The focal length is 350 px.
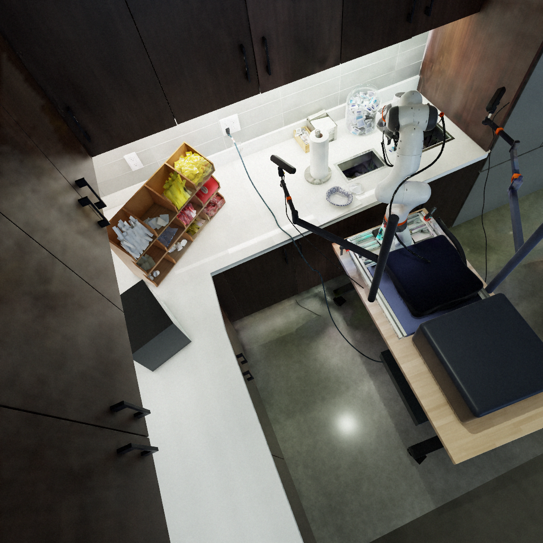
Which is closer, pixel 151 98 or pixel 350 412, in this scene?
pixel 151 98

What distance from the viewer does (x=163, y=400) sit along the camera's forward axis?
1.64 meters

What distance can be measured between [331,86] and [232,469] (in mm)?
2195

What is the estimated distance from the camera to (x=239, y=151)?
7.331 ft

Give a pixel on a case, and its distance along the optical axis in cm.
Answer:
[494,360], 144.1 cm

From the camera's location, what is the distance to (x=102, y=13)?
4.030 ft

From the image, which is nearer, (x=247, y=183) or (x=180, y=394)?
(x=180, y=394)

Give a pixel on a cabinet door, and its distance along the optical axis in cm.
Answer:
[113, 95], 145.3 cm

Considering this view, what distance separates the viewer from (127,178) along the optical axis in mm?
2178

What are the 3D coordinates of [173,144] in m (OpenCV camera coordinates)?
(-0.587, -0.762, 2.115)

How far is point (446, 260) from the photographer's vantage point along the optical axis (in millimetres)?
1744

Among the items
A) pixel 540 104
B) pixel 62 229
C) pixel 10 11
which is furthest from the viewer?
pixel 540 104

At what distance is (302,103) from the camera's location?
223.7 centimetres

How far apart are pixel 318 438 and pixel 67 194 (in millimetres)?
1975

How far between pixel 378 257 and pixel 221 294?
3.546 feet

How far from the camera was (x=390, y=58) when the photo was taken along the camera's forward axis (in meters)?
2.23

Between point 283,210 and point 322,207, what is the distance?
23.3 cm

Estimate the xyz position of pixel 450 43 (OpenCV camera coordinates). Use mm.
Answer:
(1048, -1333, 2058)

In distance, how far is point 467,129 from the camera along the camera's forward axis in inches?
86.60
